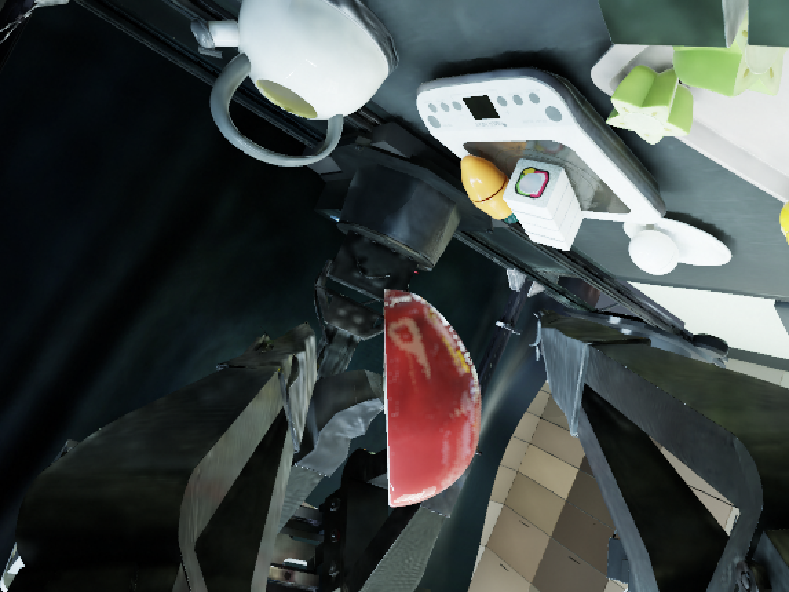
Q: Tool tip moves 200 mm along its heading. Still short of the kettle @ (273, 39) afterwards? Return JSON.
A: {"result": true}
Q: Quick one: fingertip distance to pixel (753, 124), in millimeters? Return JSON.
A: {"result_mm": 308}
Q: Tell me the distance from the camera to pixel (284, 55). Answer in millimeters. Return JSON.
A: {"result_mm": 416}
Q: In which direction and by how much should the end effector translate sideways to align with the kettle @ (273, 39), in millimeters? Return JSON. Use signs: + is left.
A: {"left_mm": 84}
